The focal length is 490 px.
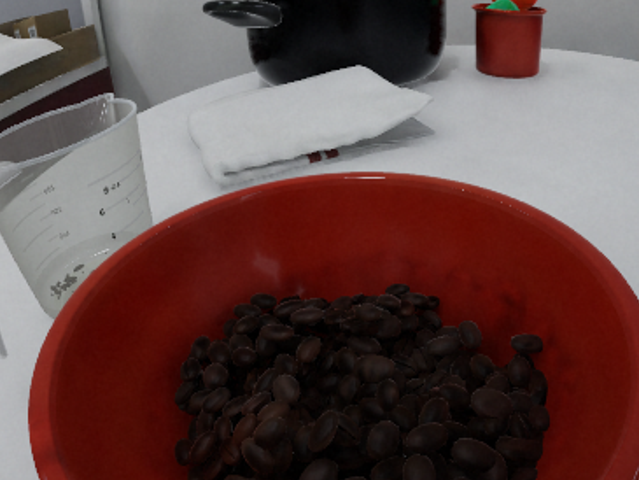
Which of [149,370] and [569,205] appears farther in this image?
[569,205]

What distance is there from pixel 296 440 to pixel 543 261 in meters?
0.093

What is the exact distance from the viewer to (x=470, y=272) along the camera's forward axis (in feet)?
0.562

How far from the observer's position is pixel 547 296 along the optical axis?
143mm

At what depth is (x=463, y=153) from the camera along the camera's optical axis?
341mm

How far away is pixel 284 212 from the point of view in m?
0.189

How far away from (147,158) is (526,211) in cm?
32.7

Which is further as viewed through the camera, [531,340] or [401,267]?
[401,267]

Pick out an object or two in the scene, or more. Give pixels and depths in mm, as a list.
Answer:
- coffee bean [417,444]: 117 mm
- clear measuring cup [90,205]: 184 mm
- white towel [242,127]: 383 mm

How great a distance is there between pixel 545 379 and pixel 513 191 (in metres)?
0.176

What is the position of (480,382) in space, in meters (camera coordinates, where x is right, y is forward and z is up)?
(0.050, 0.145, -0.045)

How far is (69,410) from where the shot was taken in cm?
10.9

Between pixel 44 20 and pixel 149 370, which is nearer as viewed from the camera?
pixel 149 370

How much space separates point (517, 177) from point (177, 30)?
0.947 metres

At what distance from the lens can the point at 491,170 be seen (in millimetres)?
313

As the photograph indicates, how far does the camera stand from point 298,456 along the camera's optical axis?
0.123 meters

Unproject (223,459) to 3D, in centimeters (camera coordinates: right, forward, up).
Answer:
(-2.8, 13.0, -6.2)

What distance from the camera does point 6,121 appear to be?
78.7 centimetres
